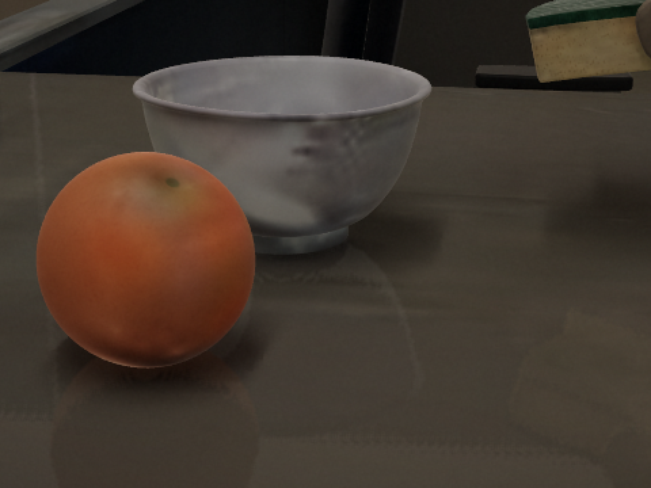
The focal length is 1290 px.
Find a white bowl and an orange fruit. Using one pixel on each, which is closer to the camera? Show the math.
White bowl: at (300, 170), depth ≈ 51.8 cm
Orange fruit: at (107, 266), depth ≈ 41.2 cm
Depths: 41.2 < 51.8
Closer to the camera: orange fruit
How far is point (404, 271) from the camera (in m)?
0.542
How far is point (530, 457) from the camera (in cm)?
38.8
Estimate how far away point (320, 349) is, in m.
0.464
